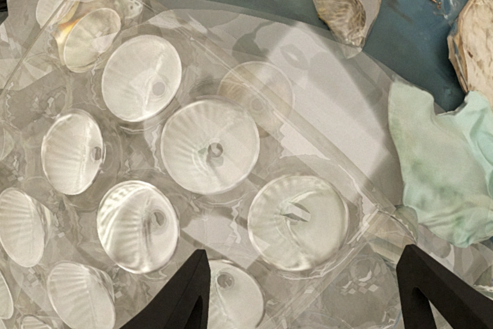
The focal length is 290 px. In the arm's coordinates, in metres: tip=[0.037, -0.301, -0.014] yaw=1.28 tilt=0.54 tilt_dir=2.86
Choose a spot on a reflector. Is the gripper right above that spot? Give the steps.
Reflector: pixel (341, 210)
Spot straight below the gripper: (300, 239)
Gap right in the picture ≈ 0.022 m
Gap up in the picture ≈ 0.010 m
Picture right, in the arm's axes = (cos(yaw), sin(yaw)) = (cos(1.28), sin(1.28)) = (0.287, 0.958)
Picture up, in the arm's axes = (-sin(yaw), cos(yaw)) = (-0.958, 0.287)
Move = gap right * picture right + gap up * picture up = 0.022 * (0.287, 0.958) + 0.010 * (-0.958, 0.287) = (-0.003, 0.024) m
New position = tip + move = (0.037, -0.301) + (-0.003, 0.024) = (0.034, -0.277) m
Distance to move = sqrt((-0.003)^2 + 0.024^2) = 0.024 m
Lined up (within 0.02 m)? 0.024 >= 0.02, so no
